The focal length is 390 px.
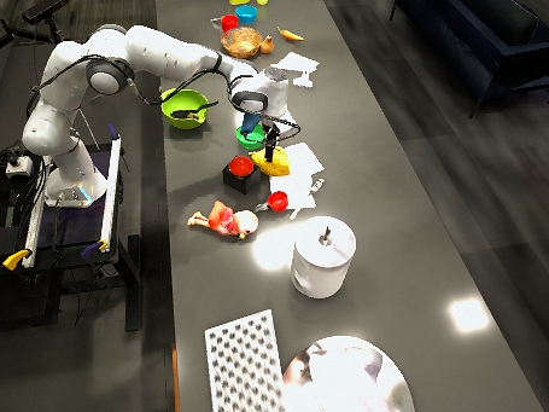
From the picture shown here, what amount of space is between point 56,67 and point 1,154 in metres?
0.799

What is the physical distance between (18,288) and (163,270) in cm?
70.5

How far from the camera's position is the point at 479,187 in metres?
2.683

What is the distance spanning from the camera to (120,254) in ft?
6.042

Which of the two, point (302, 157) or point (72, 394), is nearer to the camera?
point (302, 157)

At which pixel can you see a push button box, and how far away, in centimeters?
(239, 167), 136.9 centimeters

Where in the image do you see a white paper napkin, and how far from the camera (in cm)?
[305,156], 155.5 cm

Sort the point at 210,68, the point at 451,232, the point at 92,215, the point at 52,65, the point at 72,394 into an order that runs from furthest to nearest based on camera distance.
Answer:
the point at 451,232 → the point at 72,394 → the point at 92,215 → the point at 210,68 → the point at 52,65

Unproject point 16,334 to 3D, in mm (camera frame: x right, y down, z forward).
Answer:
(-1340, 664, 2011)

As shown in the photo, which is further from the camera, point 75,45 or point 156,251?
point 156,251

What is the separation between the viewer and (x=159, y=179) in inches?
104.21

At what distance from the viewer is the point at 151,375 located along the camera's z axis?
190.9 centimetres

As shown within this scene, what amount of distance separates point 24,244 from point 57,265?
142 mm

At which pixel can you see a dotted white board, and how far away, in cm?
(240,367), 104.4 cm

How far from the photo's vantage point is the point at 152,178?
2651mm

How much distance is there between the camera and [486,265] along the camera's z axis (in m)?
2.324

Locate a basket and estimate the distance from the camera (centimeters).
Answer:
(244, 40), 201.7 centimeters

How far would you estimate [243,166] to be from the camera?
53.93 inches

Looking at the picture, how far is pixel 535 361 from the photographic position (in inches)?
78.51

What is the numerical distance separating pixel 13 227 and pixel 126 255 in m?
0.619

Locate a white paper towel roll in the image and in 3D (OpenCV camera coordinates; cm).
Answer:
(321, 265), at (12.5, 15.7, 102.4)

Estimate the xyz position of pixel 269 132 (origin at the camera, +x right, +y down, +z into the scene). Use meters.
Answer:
(-0.016, -0.243, 1.280)
